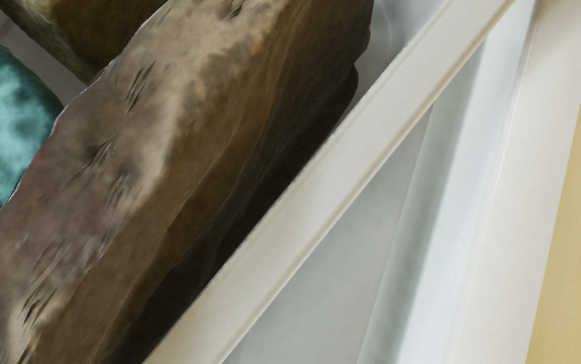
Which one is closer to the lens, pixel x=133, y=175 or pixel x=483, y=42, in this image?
Pixel x=133, y=175.
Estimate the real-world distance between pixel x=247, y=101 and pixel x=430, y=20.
About 4.5 centimeters.
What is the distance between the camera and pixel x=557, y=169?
About 17.0 centimeters.
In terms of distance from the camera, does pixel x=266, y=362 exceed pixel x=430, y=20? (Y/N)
Y.
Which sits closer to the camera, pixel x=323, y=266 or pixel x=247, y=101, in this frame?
Pixel x=247, y=101.
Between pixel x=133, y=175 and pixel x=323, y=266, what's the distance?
About 10.2 centimeters.
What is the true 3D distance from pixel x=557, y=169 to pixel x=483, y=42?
About 9.0 centimeters.
